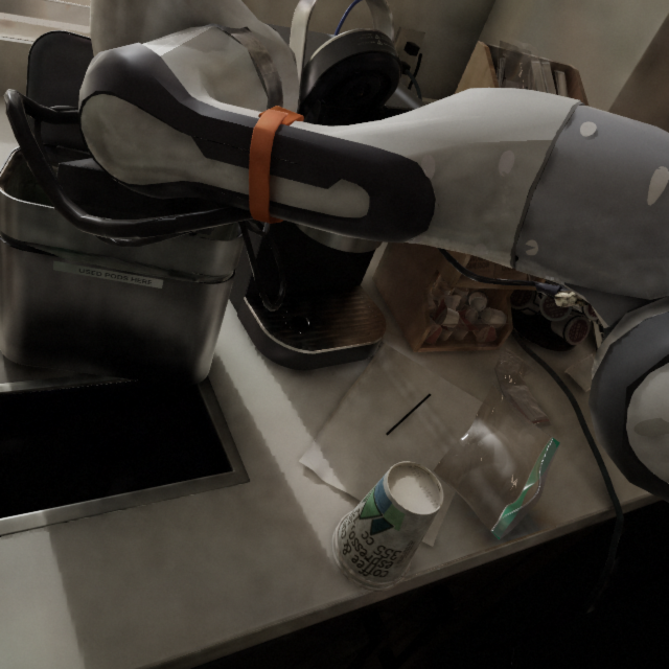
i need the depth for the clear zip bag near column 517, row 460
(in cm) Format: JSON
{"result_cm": 77.1}
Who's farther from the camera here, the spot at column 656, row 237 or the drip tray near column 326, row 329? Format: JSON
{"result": "drip tray near column 326, row 329"}
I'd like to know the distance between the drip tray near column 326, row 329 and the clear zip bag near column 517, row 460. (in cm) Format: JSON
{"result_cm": 30.4}
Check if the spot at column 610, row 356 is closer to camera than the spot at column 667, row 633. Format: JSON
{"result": true}
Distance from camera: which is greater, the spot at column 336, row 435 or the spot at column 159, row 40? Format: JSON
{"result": "spot at column 336, row 435"}
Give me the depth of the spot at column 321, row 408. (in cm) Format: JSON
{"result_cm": 81.3}
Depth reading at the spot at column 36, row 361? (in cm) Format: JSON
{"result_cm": 71.0}
